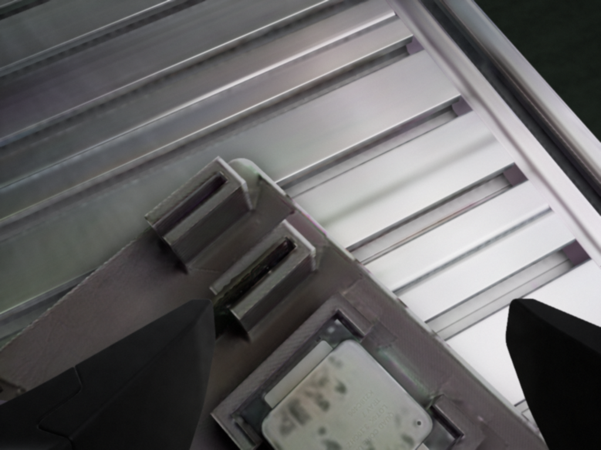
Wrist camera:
The spot at (3, 297) lies at roughly 8.0 inches from the camera.
Of the spot at (470, 340) and the spot at (280, 48), nearest the camera position is the spot at (470, 340).
The spot at (478, 327) is at a depth of 7.6 inches.
In camera coordinates, the spot at (496, 378) has a depth of 7.3 inches.
